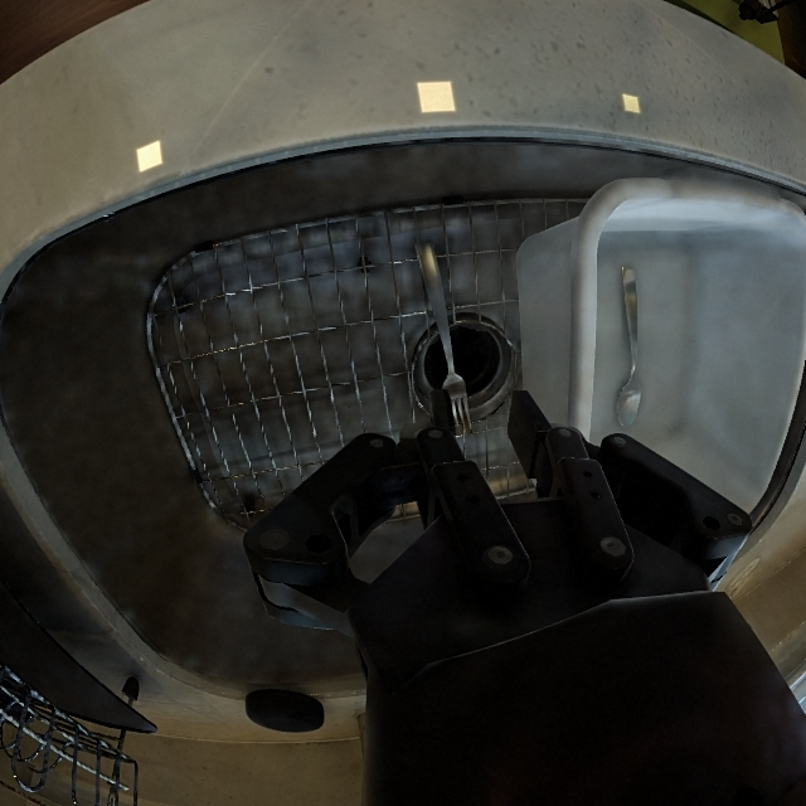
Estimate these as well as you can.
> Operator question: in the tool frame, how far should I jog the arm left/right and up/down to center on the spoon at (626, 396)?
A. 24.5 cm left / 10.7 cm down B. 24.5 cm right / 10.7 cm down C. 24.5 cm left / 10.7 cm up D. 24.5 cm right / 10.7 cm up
B
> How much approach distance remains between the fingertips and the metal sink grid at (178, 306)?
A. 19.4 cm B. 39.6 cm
A
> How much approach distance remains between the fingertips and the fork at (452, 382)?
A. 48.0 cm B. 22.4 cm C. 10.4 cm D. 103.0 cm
B
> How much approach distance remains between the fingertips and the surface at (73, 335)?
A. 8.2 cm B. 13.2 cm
A
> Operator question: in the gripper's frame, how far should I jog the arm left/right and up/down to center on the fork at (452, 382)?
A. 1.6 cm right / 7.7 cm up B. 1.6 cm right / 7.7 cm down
B
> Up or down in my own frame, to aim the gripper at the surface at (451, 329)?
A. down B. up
A
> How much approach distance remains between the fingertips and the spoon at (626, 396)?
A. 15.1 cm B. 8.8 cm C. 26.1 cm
C
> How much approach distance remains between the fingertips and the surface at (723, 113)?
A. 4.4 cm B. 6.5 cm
A
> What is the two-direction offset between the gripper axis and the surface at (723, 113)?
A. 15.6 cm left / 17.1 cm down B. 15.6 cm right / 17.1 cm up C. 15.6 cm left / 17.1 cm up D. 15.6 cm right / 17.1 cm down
B
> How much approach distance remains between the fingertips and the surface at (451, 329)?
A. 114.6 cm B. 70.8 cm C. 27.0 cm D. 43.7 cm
C
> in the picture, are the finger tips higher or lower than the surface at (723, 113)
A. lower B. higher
A
